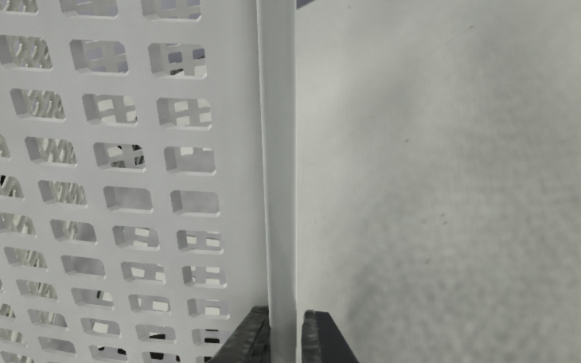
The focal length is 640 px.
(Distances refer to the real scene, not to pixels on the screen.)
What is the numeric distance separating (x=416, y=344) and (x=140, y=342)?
27.2 centimetres

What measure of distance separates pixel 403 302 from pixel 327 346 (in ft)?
1.047

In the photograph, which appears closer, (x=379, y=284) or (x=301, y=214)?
(x=379, y=284)

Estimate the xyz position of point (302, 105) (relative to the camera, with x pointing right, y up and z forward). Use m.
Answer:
(0.011, 0.075, 0.632)

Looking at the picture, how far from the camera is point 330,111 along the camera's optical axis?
59.9 centimetres

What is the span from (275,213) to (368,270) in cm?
35.2

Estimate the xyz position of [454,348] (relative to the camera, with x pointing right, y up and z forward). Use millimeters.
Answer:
(97, -99, 381)

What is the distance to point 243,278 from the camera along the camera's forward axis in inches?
5.54

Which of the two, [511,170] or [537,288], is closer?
[537,288]

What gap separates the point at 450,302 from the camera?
0.401 m

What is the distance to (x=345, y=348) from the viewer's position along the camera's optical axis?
11.3 centimetres

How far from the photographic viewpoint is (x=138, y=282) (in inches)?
5.70

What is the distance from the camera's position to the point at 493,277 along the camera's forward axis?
39.5 centimetres

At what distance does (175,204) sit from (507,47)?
0.447m

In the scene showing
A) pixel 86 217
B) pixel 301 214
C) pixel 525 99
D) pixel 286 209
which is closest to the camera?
pixel 286 209

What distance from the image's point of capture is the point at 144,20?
0.105m

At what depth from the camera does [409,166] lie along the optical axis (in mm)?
495

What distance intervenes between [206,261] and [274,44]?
6.0 cm

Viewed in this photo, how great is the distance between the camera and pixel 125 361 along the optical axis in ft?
0.543

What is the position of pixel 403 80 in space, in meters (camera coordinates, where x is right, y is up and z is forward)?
(0.099, 0.088, 0.565)

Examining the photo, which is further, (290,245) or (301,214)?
(301,214)

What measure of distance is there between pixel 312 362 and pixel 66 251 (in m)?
0.066

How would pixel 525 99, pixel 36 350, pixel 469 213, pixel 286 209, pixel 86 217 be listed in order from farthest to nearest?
pixel 525 99 > pixel 469 213 > pixel 36 350 > pixel 86 217 > pixel 286 209
